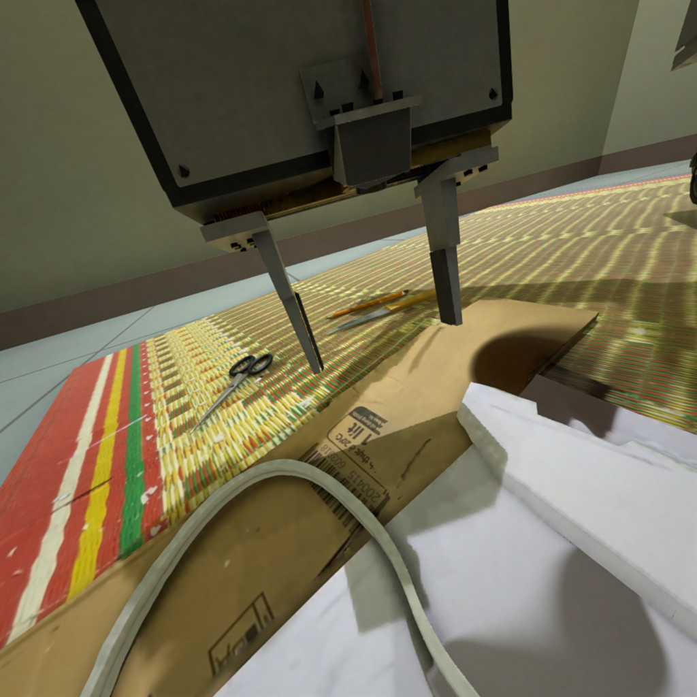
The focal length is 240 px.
The straight-line distance between the white foam board offcut at [654, 529] and the spot at pixel [517, 151] is 184.0 cm.
The nearer to the camera, of the white foam board offcut at [654, 529] and the long thin strip at [460, 685], is the long thin strip.
The spot at pixel [120, 314] sits 88.6 cm from the camera.
Seen from the camera, of the spot at pixel [271, 361] and the spot at pixel [517, 151] the further one is the spot at pixel [517, 151].
The difference in camera distance, the spot at pixel [56, 116] minus the spot at pixel [657, 412], is 52.2 cm.
Comparing the spot at pixel [425, 89] and the spot at pixel [390, 337], the more distant object is the spot at pixel [390, 337].
The direct distance between the spot at pixel [271, 361] and the long thin strip at [460, 685] works out to 28.9 cm.
